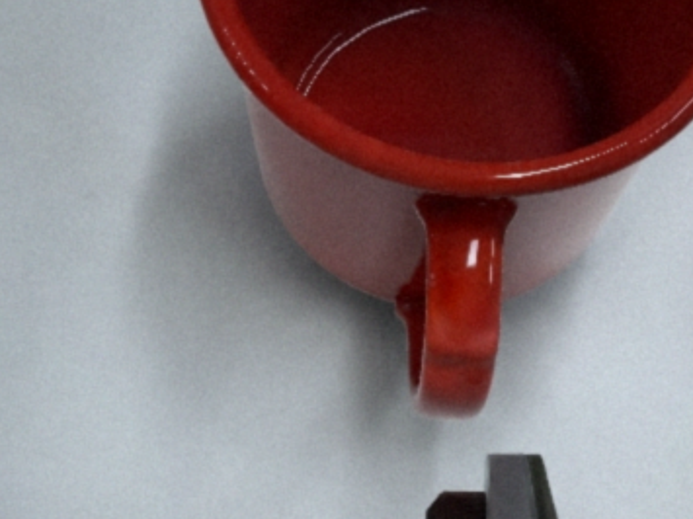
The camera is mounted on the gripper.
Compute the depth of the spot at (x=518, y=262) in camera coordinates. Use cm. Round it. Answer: 25 centimeters
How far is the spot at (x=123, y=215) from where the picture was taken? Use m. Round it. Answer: 0.29 meters
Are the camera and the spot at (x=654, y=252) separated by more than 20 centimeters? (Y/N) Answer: Y
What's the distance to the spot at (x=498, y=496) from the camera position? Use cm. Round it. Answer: 15 centimeters
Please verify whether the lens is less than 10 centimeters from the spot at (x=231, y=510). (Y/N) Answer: N
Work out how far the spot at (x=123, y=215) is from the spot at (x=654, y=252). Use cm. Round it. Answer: 11 centimeters
